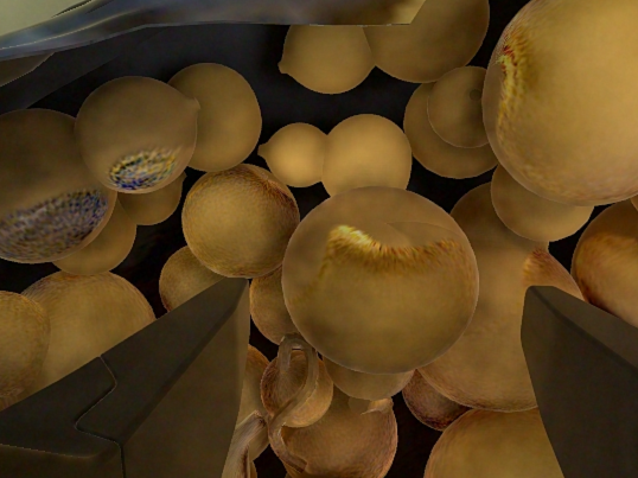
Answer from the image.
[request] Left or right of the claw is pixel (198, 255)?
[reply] That's left.
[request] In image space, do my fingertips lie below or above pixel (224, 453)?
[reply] The fingertips appear above pixel (224, 453) in the frame.
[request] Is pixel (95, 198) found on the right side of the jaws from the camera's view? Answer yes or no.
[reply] No
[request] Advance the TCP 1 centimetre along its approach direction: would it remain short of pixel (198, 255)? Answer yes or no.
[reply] Yes
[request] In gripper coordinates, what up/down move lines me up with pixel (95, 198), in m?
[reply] The gripper should go 0.016 metres up.
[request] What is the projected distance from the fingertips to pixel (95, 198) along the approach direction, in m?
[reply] 0.009 metres.
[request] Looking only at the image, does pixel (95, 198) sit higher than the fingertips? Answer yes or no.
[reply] Yes.
